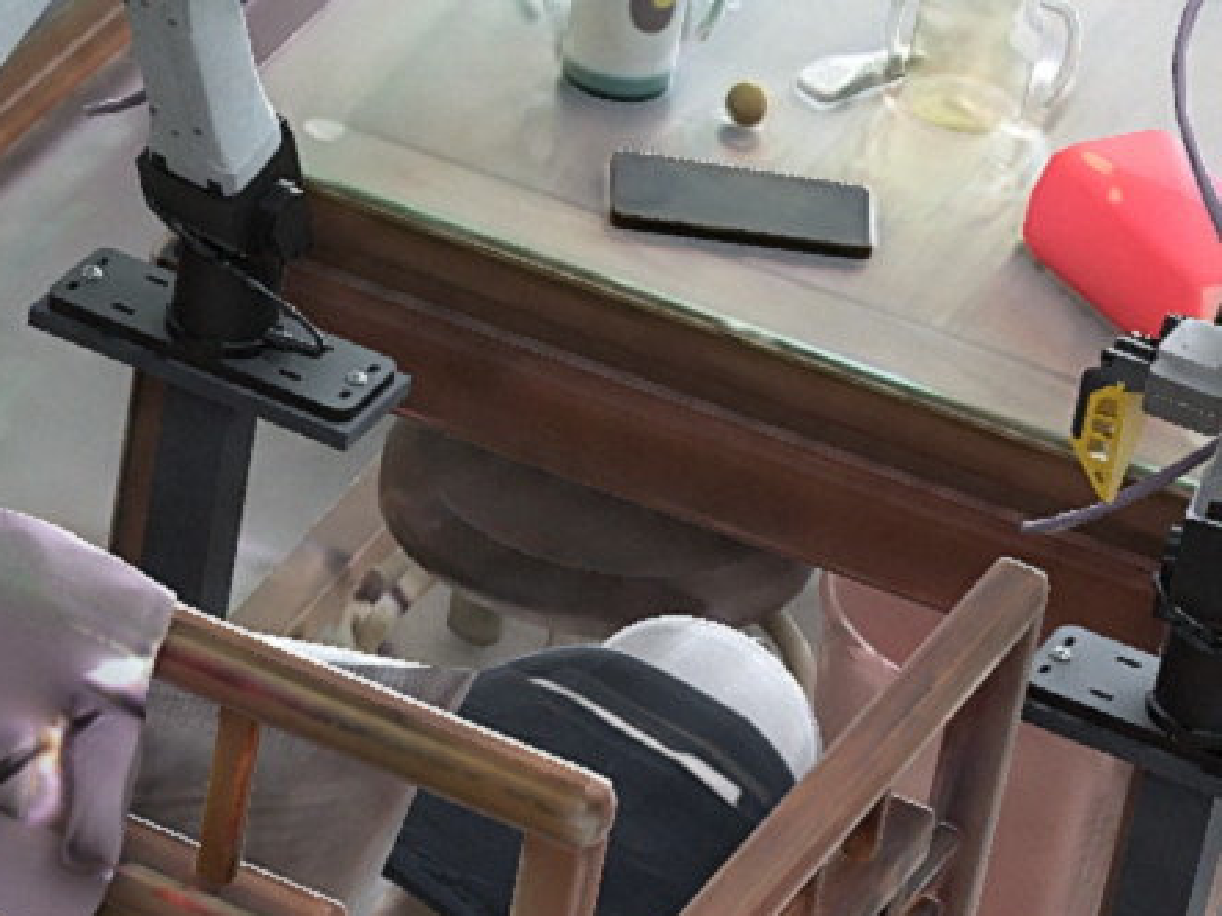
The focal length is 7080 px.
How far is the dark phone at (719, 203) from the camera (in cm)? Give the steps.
Actual span ≈ 15.8 cm
Endpoints: (609, 187), (871, 226)
Apparent span = sqrt((871 - 609)^2 + (226 - 187)^2) = 265 px
Distance = focal length * actual span / apparent span = 7080 * 15.8 / 265 = 422.1 cm
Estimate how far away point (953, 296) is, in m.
4.196
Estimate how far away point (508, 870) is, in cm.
346.2
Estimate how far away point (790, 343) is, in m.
4.128
